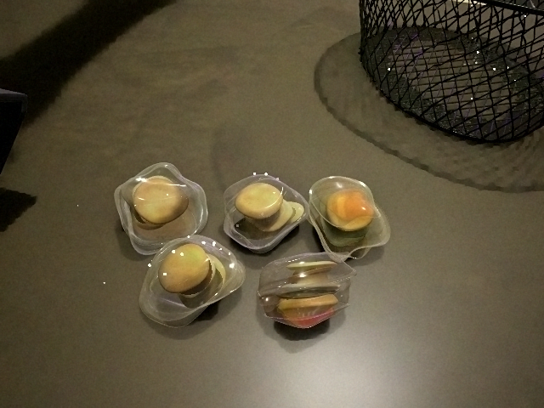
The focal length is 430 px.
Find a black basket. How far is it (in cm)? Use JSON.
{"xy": [501, 129], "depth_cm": 29.7}
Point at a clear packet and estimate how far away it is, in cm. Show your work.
Pixel: (359, 224)
Edges: (324, 177), (366, 253)
Apparent size = sqrt((366 - 324)^2 + (253 - 177)^2) = 87 px
Physical size ≈ 4.5 cm
Distance = focal length * physical size / apparent size = 430 * 4.5 / 87 = 22.2 cm
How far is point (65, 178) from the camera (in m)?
0.27
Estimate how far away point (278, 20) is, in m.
0.40
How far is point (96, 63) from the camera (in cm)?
34.7
